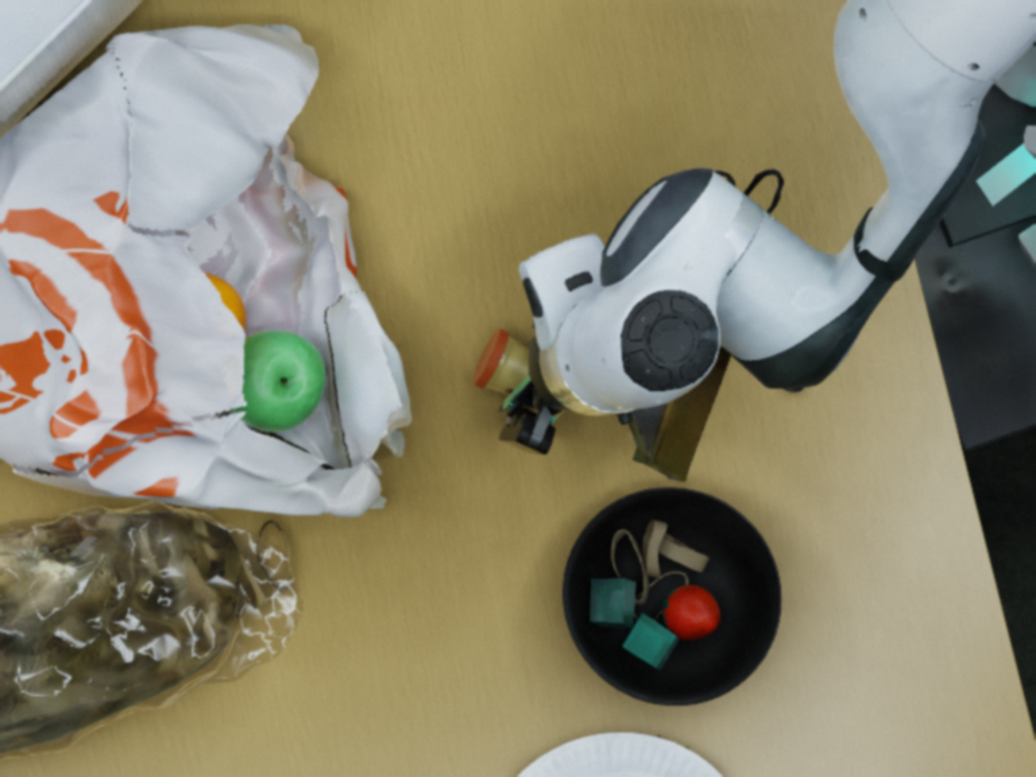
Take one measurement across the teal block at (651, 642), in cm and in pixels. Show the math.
Actual span ≈ 3.5 cm
Edges: (632, 630), (670, 654)
Span in the image = √((670 − 632)² + (654 − 630)²) = 45 px
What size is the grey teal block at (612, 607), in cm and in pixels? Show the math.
Actual span ≈ 3.8 cm
Edges: (612, 579), (612, 627)
Span in the image = 627 − 579 = 48 px
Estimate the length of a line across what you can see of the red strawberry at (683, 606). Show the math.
Actual span ≈ 4.6 cm
Edges: (669, 592), (710, 633)
Span in the image = √((710 − 669)² + (633 − 592)²) = 58 px
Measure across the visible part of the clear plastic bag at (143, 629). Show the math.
Actual span ≈ 15.4 cm
Edges: (124, 508), (156, 708)
Span in the image = √((156 − 124)² + (708 − 508)²) = 203 px
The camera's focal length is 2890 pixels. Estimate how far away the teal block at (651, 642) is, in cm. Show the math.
Depth = focal length × actual span ÷ span in the image = 2890 × 3.5 ÷ 45 = 224.8 cm
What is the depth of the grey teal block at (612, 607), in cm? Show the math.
Depth = focal length × actual span ÷ span in the image = 2890 × 3.8 ÷ 48 = 228.8 cm
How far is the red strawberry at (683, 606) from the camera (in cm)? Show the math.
Depth = focal length × actual span ÷ span in the image = 2890 × 4.6 ÷ 58 = 229.2 cm
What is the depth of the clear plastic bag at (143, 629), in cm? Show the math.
Depth = focal length × actual span ÷ span in the image = 2890 × 15.4 ÷ 203 = 219.2 cm
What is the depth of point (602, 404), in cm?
206.6
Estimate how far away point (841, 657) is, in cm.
230.3
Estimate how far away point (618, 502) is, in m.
2.242
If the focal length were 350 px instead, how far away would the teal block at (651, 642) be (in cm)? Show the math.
Depth = focal length × actual span ÷ span in the image = 350 × 3.5 ÷ 45 = 27.2 cm
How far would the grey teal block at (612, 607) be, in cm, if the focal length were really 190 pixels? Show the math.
Depth = focal length × actual span ÷ span in the image = 190 × 3.8 ÷ 48 = 15.0 cm
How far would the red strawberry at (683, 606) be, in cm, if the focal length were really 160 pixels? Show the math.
Depth = focal length × actual span ÷ span in the image = 160 × 4.6 ÷ 58 = 12.7 cm
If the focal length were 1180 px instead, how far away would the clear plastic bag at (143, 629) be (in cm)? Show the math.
Depth = focal length × actual span ÷ span in the image = 1180 × 15.4 ÷ 203 = 89.5 cm
